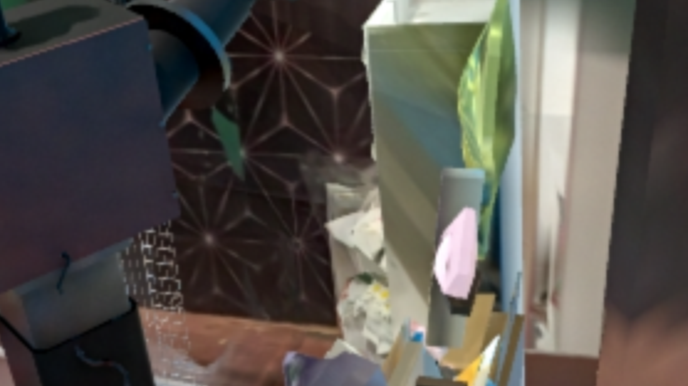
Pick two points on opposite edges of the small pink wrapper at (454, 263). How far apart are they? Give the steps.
True size ≈ 9.4 cm
Endpoints: (450, 294), (463, 208)
Size in pixels = √((463 - 450)² + (294 - 208)²) = 87 px
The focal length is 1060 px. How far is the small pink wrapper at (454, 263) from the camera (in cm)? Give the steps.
Distance = focal length × true size / size in pixels = 1060 × 9.4 / 87 = 114.5 cm
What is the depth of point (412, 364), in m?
1.411
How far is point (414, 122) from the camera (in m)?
1.752
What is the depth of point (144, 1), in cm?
132.4
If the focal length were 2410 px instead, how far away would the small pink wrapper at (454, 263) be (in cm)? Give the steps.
Distance = focal length × true size / size in pixels = 2410 × 9.4 / 87 = 260.4 cm
